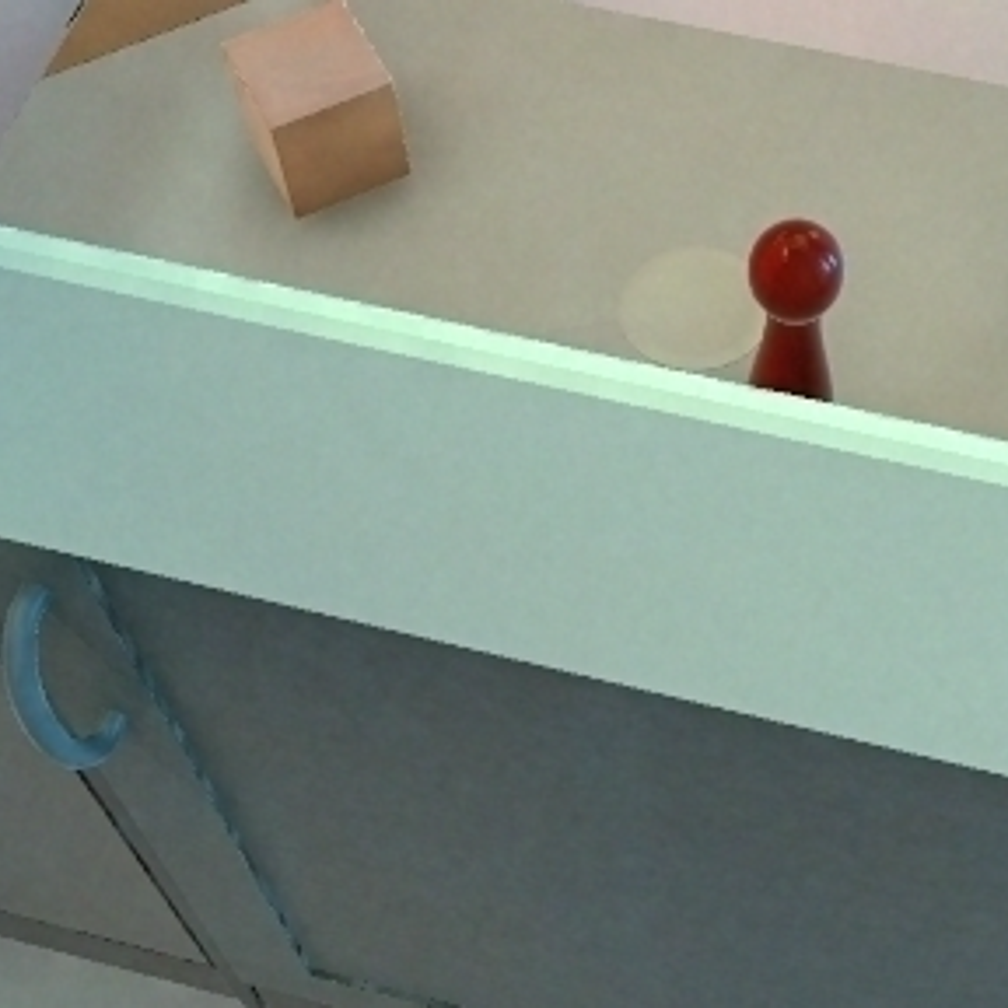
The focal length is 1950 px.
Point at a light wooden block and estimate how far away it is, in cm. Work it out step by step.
Position in the image: (341, 141)
Endpoints: (284, 18), (355, 195)
Span in the image = √((355 - 284)² + (195 - 18)²) = 191 px
Actual span ≈ 4.1 cm
Distance = focal length × actual span / span in the image = 1950 × 4.1 / 191 = 41.9 cm
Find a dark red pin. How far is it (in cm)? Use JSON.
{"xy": [799, 250], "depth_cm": 34.2}
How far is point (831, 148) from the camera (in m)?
0.452
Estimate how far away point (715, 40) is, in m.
0.470
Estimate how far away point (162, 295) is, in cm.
31.6
